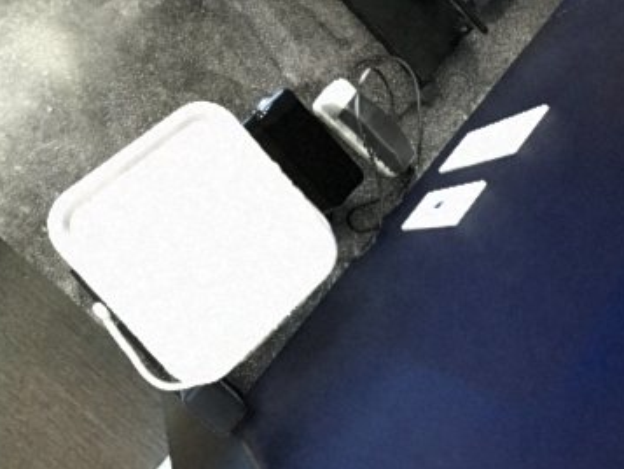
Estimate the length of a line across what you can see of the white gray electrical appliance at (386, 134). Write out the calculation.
Real size ≈ 11.4 cm
Opposite edges: (373, 101), (401, 173)
Size in the image = √((401 − 373)² + (173 − 101)²) = 77 px
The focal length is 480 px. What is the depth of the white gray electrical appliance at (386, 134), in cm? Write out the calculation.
Distance = focal length × real size / size in the image = 480 × 11.4 / 77 = 71.1 cm
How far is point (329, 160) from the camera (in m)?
0.611
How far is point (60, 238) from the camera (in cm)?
37.6
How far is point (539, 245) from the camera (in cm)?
40.0
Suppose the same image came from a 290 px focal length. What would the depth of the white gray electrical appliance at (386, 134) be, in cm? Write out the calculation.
Distance = focal length × real size / size in the image = 290 × 11.4 / 77 = 42.9 cm
